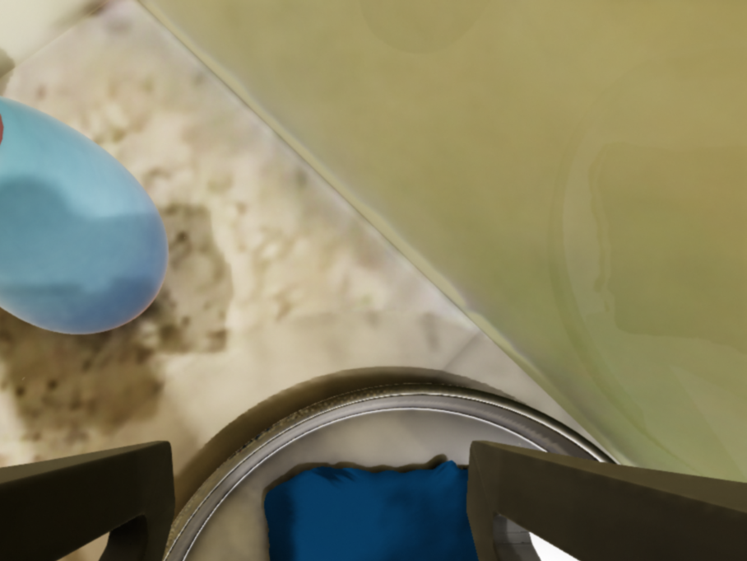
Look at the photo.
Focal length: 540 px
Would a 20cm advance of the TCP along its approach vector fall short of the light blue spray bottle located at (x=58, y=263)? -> no
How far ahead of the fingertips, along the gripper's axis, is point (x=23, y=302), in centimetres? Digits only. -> 11.8
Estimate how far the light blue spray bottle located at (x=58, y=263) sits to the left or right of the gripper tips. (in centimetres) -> left by 9.7
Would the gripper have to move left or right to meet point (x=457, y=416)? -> right
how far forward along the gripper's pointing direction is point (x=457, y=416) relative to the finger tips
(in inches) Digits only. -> 6.9
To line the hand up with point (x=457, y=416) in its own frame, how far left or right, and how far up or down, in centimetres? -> right by 7.0 / down by 6.4
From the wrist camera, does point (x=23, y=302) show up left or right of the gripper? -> left
